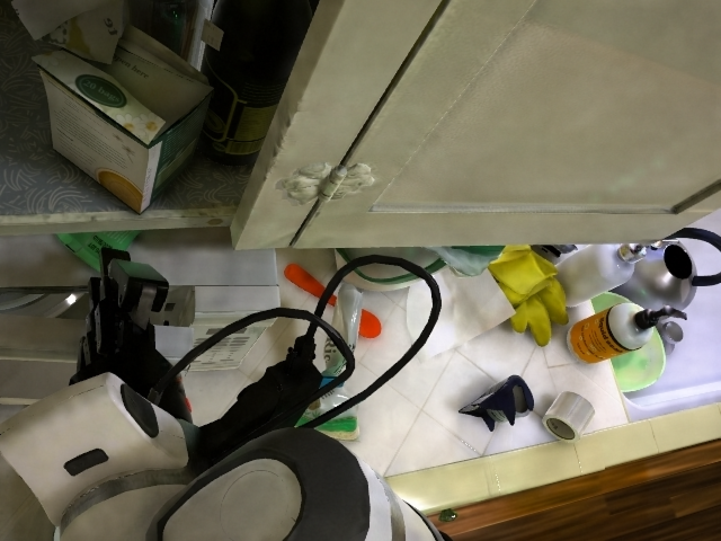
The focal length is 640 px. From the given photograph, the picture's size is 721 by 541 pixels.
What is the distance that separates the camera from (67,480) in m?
0.334

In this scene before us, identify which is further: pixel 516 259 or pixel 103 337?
pixel 516 259

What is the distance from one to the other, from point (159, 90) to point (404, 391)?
1.955 ft

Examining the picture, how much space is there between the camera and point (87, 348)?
460mm

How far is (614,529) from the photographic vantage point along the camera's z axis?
6.444 feet

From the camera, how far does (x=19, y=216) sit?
0.447 metres

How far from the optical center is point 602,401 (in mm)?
1002

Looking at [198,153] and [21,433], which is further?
[198,153]

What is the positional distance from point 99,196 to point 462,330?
2.006ft

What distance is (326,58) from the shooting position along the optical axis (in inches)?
12.02

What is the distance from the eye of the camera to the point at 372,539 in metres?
0.287

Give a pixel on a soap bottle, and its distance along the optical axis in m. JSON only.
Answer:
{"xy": [581, 337], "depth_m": 0.981}

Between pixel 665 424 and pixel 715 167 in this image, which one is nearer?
pixel 715 167

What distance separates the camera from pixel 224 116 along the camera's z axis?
0.453 m

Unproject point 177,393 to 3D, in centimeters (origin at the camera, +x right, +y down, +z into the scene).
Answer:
(-11.5, 7.8, 40.6)

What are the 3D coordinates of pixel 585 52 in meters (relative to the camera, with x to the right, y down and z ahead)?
(0.121, -0.118, 0.347)

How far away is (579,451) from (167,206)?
0.733 metres

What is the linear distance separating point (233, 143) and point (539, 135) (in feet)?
0.720
